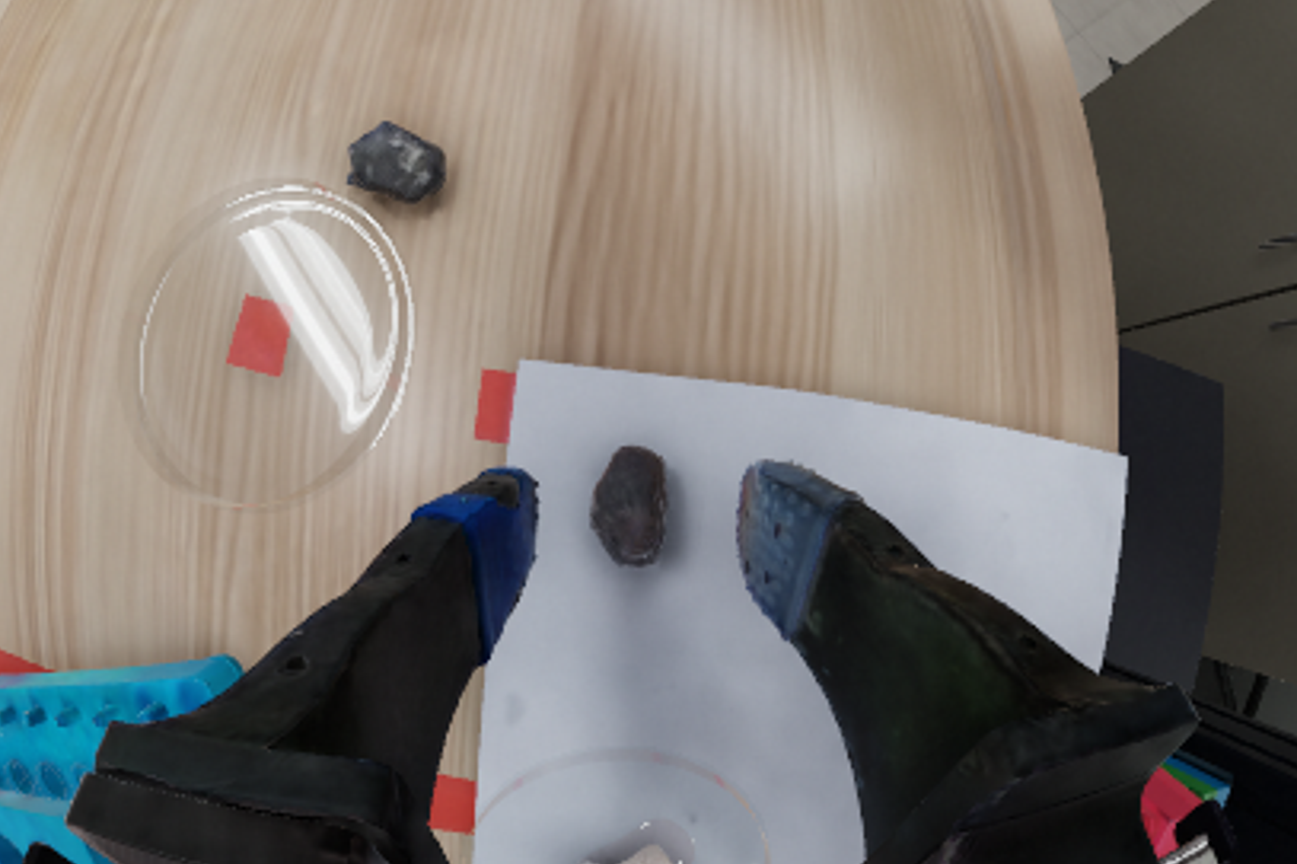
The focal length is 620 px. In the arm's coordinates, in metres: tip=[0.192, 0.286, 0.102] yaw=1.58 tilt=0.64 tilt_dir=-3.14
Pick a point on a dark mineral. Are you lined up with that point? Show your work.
Dark mineral: pixel (623, 498)
Going straight down, the gripper lands at: (627, 473)
Error right in the image ≈ -0.001 m
Error up in the image ≈ -0.005 m
Image right, in the arm's axes = (cos(yaw), sin(yaw)) = (cos(1.58), sin(1.58)) = (-0.009, 1.000)
Image up, in the arm's axes = (-sin(yaw), cos(yaw)) = (-1.000, -0.009)
Move = error right * image right + error up * image up = -0.001 * (-0.009, 1.000) + (-0.005) * (-1.000, -0.009) = (0.005, -0.001) m
New position = tip + move = (0.192, 0.286) + (0.005, -0.001) = (0.197, 0.285) m
Distance to move = sqrt(0.005^2 + (-0.001)^2) = 0.005 m
Lined up (within 0.02 m)? 0.005 < 0.02, so yes
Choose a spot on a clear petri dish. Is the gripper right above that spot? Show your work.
Clear petri dish: pixel (275, 294)
Going straight down, the gripper lands at: (627, 473)
Error right in the image ≈ -0.097 m
Error up in the image ≈ 0.055 m
Image right, in the arm's axes = (cos(yaw), sin(yaw)) = (cos(1.58), sin(1.58)) = (-0.009, 1.000)
Image up, in the arm's axes = (-sin(yaw), cos(yaw)) = (-1.000, -0.009)
Move = error right * image right + error up * image up = -0.097 * (-0.009, 1.000) + 0.055 * (-1.000, -0.009) = (-0.054, -0.097) m
New position = tip + move = (0.192, 0.286) + (-0.054, -0.097) = (0.138, 0.189) m
Distance to move = sqrt((-0.054)^2 + (-0.097)^2) = 0.111 m
Lined up (within 0.02 m)? 0.111 >= 0.02, so no
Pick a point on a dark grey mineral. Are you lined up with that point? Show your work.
Dark grey mineral: pixel (380, 154)
Going straight down, the gripper lands at: (627, 473)
Error right in the image ≈ -0.063 m
Error up in the image ≈ 0.089 m
Image right, in the arm's axes = (cos(yaw), sin(yaw)) = (cos(1.58), sin(1.58)) = (-0.009, 1.000)
Image up, in the arm's axes = (-sin(yaw), cos(yaw)) = (-1.000, -0.009)
Move = error right * image right + error up * image up = -0.063 * (-0.009, 1.000) + 0.089 * (-1.000, -0.009) = (-0.088, -0.064) m
New position = tip + move = (0.192, 0.286) + (-0.088, -0.064) = (0.104, 0.222) m
Distance to move = sqrt((-0.088)^2 + (-0.064)^2) = 0.109 m
Lined up (within 0.02 m)? 0.109 >= 0.02, so no
